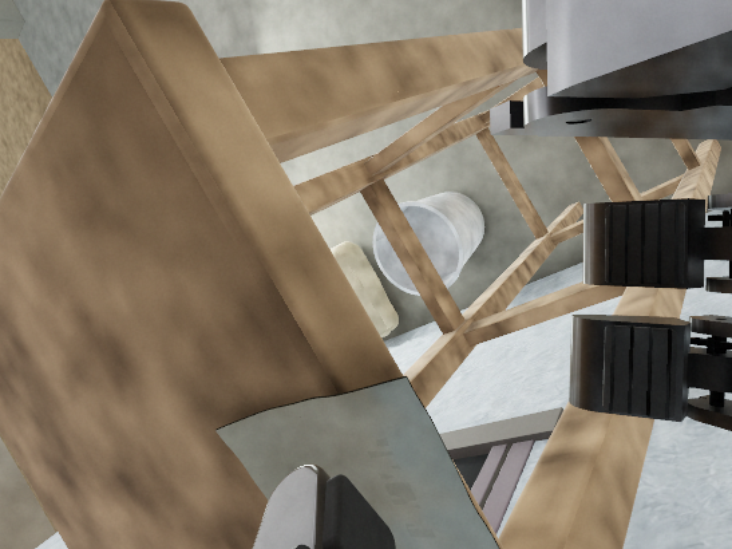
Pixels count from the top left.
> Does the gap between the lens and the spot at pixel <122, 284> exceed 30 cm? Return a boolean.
False
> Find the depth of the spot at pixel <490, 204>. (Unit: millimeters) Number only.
1604
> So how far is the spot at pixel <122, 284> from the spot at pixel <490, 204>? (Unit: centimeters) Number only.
152.4
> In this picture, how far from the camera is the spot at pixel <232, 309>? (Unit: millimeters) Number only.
146
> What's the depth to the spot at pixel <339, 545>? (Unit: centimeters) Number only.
8.0
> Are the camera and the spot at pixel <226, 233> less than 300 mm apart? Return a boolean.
True
